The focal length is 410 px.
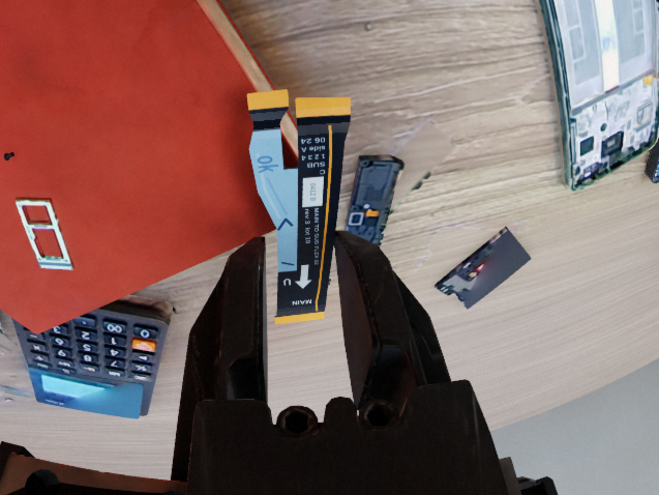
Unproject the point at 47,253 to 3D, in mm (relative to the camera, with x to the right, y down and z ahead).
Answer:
(-108, 4, 131)

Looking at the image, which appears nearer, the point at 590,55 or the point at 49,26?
the point at 49,26

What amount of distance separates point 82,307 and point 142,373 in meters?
0.11

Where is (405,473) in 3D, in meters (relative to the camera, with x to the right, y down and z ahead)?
(0.009, 0.025, 0.041)

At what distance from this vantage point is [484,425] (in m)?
0.05

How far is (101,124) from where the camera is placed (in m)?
0.10

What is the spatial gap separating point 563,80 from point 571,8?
31 mm

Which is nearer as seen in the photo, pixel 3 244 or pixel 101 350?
pixel 3 244

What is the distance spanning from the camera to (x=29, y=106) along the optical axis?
0.09 m

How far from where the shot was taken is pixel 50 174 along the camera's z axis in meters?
0.11

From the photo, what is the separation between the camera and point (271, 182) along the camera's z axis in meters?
0.10

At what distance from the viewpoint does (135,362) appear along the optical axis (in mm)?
239

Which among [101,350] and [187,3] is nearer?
[187,3]

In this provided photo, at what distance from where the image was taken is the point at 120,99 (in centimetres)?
9.7

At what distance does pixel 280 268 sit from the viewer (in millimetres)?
128

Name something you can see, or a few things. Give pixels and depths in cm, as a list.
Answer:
- dark phone cover [508,257]: 23.8 cm
- red rectangular block [147,100]: 9.9 cm

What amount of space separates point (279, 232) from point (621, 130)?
7.66 inches

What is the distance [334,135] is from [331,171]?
1.1 cm
